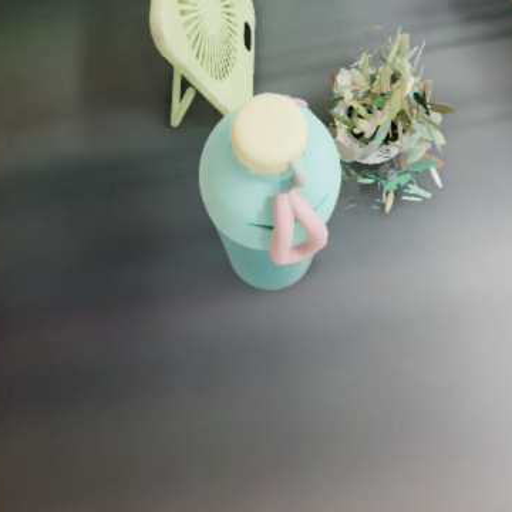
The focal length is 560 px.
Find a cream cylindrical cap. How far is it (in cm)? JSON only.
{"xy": [260, 141], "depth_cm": 23.8}
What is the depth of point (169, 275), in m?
0.512
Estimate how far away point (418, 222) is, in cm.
50.4
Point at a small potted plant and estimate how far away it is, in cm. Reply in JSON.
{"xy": [379, 135], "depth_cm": 45.9}
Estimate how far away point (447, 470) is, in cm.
46.5
